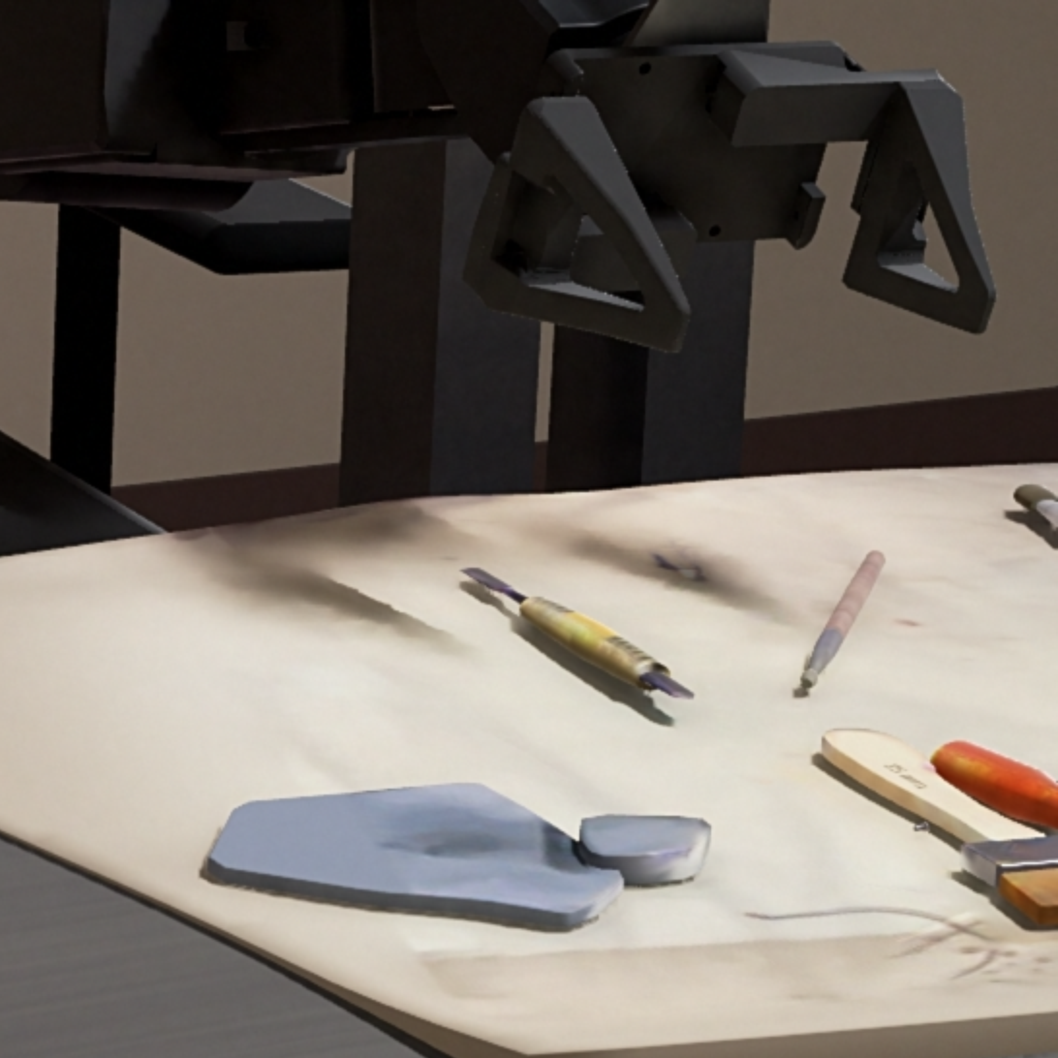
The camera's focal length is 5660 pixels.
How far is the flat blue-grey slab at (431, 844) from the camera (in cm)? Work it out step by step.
True span ≈ 11.8 cm
Edges: (226, 821), (695, 875)
Span in pixels = sqrt((695 - 226)^2 + (875 - 821)^2) = 472 px
Distance from the camera = focal length * true span / span in pixels = 5660 * 11.8 / 472 = 141.5 cm
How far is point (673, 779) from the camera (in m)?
1.48
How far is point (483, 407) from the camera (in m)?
2.18
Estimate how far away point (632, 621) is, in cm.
163.8
